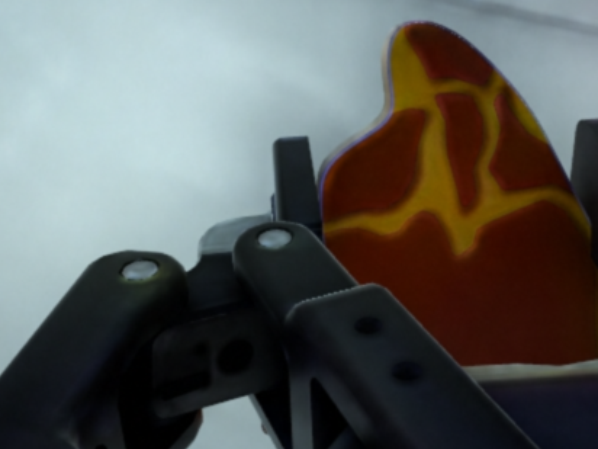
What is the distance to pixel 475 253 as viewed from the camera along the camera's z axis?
162 mm

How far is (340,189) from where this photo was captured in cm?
16.0

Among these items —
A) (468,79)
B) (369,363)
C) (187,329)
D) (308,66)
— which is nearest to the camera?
(369,363)

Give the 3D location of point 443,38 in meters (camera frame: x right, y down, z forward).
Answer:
(0.025, -0.032, 0.155)

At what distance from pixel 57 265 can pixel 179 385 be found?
95 millimetres

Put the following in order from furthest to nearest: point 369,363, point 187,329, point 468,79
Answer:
point 468,79 > point 187,329 > point 369,363

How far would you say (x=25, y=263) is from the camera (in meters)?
0.206

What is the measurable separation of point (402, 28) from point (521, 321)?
5.7 cm

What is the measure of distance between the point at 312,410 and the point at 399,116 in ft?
0.228

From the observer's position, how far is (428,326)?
16.5 centimetres

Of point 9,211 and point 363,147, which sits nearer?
point 363,147

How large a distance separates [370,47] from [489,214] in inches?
2.24

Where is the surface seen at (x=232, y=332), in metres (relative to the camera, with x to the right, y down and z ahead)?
(-0.009, 0.014, 0.120)

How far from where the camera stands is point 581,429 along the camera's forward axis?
0.298 feet

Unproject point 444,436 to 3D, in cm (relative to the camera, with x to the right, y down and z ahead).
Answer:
(1.3, 1.9, 8.1)

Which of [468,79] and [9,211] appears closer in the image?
[468,79]

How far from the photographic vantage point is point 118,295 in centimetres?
11.2

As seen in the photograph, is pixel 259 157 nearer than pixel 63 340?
No

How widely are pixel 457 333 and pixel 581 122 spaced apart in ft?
0.146

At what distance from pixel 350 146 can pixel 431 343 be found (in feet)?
0.229

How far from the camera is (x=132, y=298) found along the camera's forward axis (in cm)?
11.2

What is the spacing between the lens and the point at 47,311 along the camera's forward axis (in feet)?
0.682

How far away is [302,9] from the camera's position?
0.648 ft
